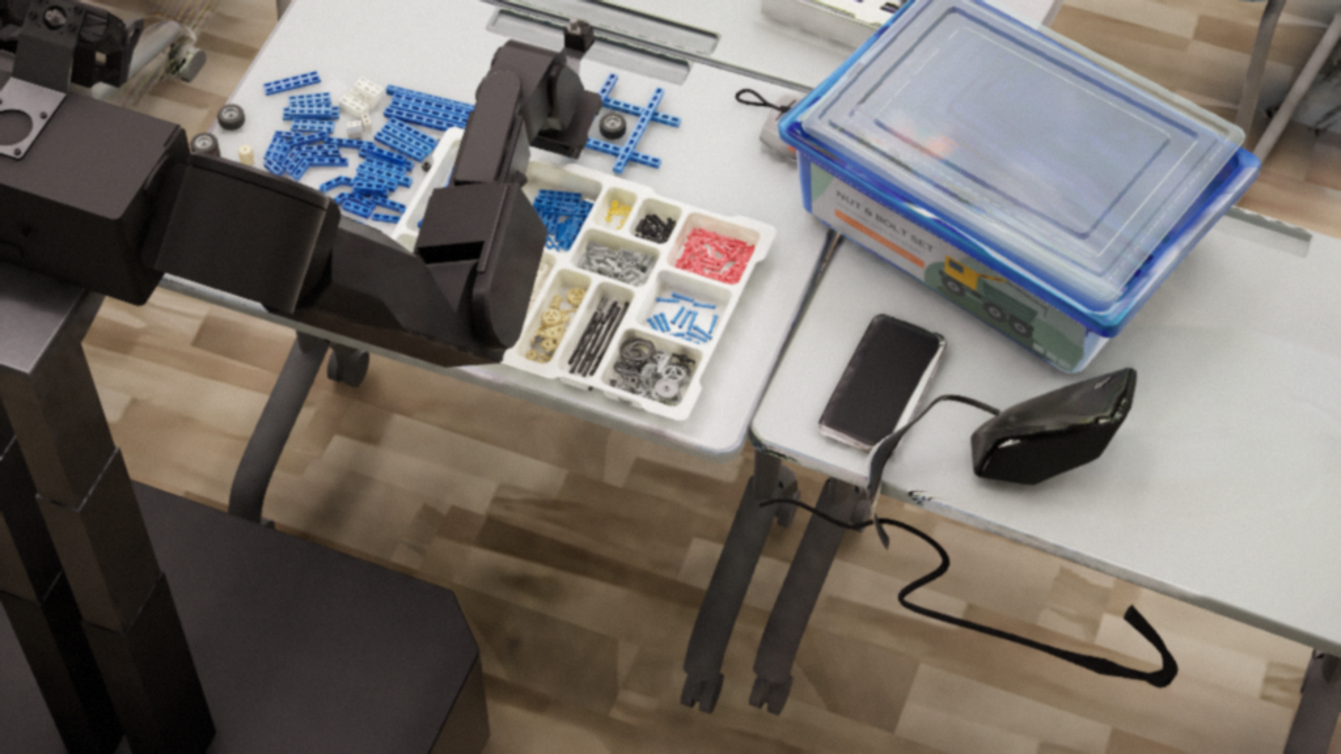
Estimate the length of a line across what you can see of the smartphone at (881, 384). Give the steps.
Actual size ≈ 8.5 cm
Endpoints: (845, 367), (919, 403)
Apparent size = sqrt((919 - 845)^2 + (403 - 367)^2) = 82 px
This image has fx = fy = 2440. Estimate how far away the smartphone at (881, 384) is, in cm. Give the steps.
Depth = focal length * actual size / apparent size = 2440 * 8.5 / 82 = 252.9 cm
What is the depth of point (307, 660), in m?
2.760
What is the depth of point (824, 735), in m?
2.987
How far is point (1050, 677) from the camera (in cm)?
303.3
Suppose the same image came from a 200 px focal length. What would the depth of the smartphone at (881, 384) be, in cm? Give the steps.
Depth = focal length * actual size / apparent size = 200 * 8.5 / 82 = 20.7 cm
